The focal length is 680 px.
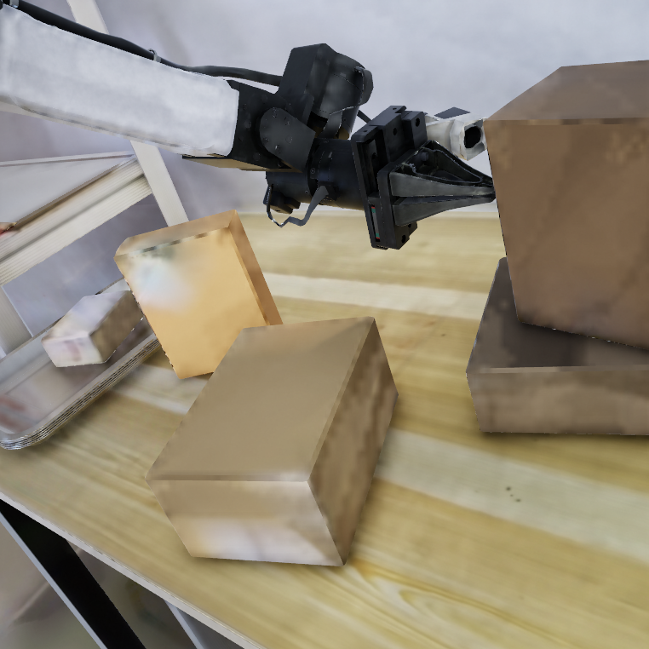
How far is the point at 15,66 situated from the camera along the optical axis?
39.2cm

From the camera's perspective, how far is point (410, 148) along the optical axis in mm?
541

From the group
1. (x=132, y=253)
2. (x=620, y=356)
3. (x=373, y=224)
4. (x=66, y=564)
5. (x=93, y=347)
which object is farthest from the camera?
(x=66, y=564)

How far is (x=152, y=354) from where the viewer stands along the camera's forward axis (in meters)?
0.793

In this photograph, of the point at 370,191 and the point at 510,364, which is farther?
the point at 370,191

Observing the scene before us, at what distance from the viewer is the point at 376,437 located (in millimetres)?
532

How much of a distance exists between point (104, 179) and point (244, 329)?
0.482 metres

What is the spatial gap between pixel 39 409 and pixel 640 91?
644 millimetres

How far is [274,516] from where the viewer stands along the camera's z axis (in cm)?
44.5

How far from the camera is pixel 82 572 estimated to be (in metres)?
0.876

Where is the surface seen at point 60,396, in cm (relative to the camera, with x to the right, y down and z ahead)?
(-29.1, 7.9, 75.0)

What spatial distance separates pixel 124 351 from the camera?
31.29 inches

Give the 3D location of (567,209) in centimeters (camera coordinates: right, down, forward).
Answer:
(15.4, -7.3, 43.2)

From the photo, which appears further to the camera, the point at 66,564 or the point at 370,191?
the point at 66,564

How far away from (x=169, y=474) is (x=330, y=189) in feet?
0.840

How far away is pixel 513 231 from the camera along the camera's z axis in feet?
1.553

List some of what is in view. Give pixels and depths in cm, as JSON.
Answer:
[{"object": "white rack", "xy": [45, 223], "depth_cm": 90.1}, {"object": "small carton", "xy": [89, 332], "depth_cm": 76.6}, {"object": "orange box", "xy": [198, 284], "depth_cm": 65.9}, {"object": "brown carton", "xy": [296, 393], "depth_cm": 49.2}]

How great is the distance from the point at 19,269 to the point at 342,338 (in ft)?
1.781
